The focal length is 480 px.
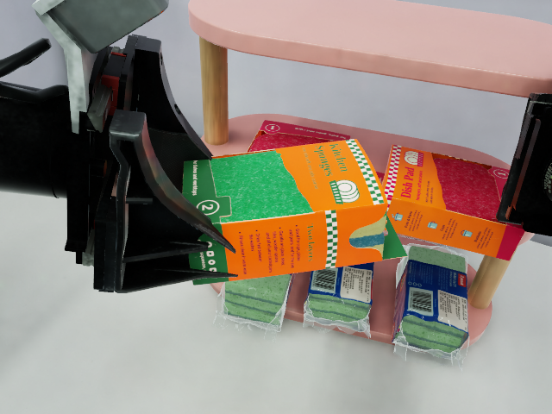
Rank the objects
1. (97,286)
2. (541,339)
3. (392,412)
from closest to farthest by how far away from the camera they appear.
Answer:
(97,286)
(392,412)
(541,339)

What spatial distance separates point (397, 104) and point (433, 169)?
0.28 metres

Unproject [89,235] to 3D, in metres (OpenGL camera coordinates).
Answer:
(-0.100, -0.015, -0.257)

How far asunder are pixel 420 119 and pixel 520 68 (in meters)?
0.37

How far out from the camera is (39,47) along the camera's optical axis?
0.21 metres

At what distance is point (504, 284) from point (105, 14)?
66.8 centimetres

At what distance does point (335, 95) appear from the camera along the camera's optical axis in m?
0.79

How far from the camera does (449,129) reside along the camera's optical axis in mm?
741

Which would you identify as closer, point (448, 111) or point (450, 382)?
point (450, 382)

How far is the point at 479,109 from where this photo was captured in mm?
707

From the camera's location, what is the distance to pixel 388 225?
1.043 feet

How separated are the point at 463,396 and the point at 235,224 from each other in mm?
430

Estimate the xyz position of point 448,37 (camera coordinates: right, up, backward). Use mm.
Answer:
(157, 154, -435)

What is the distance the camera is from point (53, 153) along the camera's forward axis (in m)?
0.23

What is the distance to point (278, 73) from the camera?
810 mm

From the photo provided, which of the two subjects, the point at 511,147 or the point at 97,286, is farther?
the point at 511,147

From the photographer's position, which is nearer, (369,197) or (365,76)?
(369,197)

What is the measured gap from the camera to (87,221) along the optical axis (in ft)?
0.80

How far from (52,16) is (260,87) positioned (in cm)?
66.6

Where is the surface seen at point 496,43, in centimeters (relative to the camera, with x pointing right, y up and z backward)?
(19.8, 14.7, -43.0)

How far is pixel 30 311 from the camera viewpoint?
0.60 meters

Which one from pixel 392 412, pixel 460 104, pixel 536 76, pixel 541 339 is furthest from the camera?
pixel 460 104

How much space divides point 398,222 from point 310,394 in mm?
227
